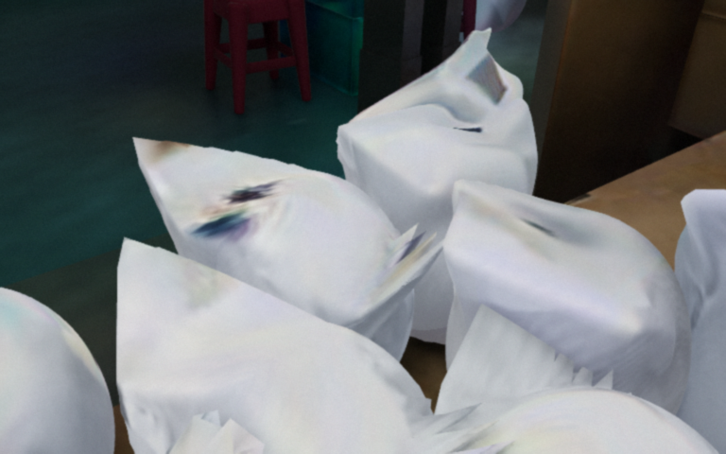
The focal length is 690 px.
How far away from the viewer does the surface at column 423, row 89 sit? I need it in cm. ~58.6cm
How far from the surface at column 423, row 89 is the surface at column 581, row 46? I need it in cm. ~151.4cm
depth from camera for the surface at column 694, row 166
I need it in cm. ~94.5cm
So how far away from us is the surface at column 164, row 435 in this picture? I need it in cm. ~33.0cm
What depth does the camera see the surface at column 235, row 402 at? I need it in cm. ~31.4cm
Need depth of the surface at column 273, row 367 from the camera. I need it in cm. ~32.5cm
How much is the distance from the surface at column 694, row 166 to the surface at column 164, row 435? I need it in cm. ~84.6cm
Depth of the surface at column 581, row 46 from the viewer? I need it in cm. ~193.5cm
